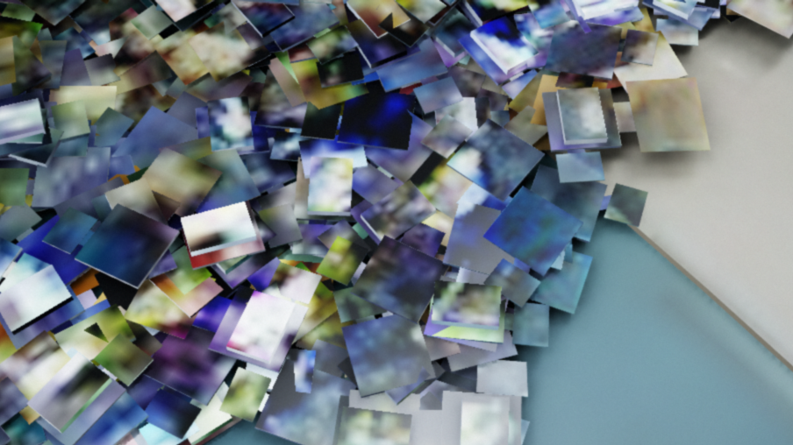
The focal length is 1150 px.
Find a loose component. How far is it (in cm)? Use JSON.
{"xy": [573, 125], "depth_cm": 19.5}
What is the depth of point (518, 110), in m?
0.202
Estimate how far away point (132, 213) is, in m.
0.189
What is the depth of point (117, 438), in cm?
17.3
